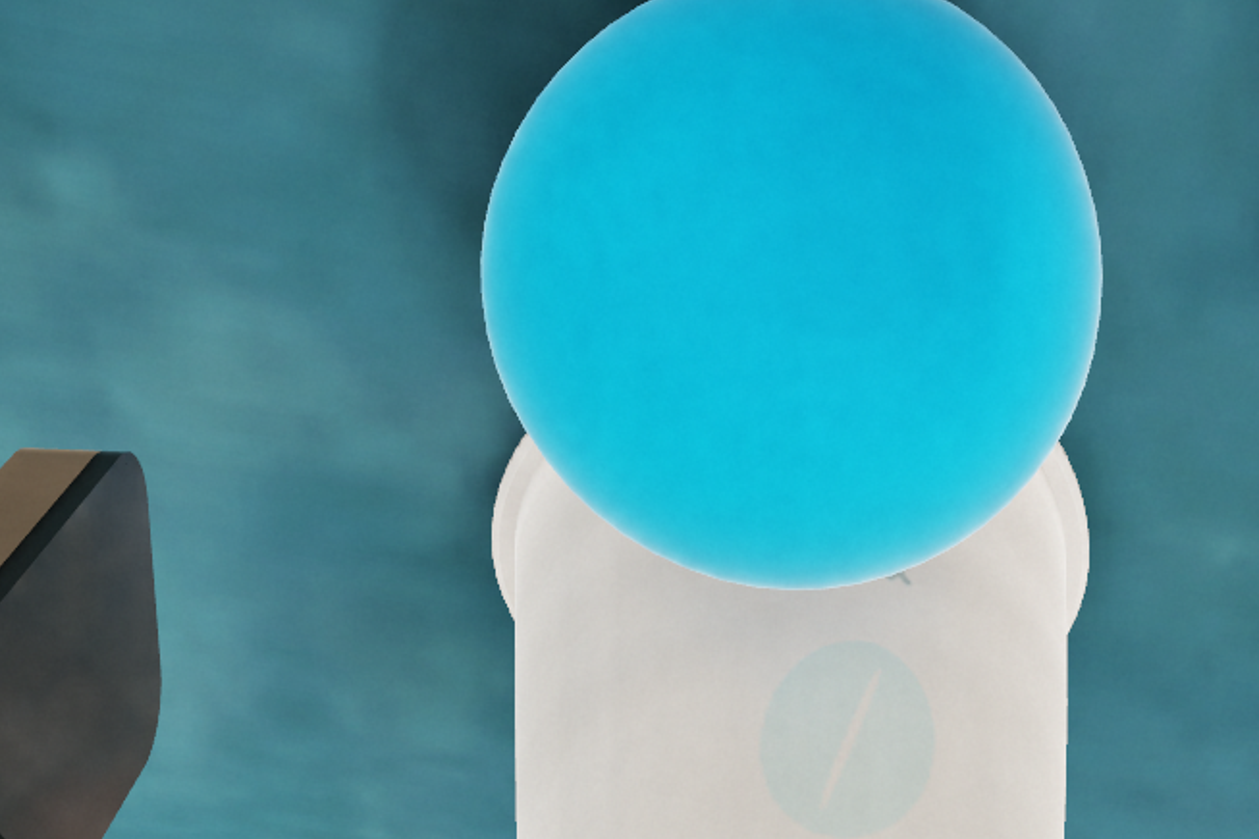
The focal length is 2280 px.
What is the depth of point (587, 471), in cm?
21.9
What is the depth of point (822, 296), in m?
0.20
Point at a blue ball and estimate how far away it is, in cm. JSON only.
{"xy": [787, 243], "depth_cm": 20.2}
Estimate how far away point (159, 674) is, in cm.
15.3
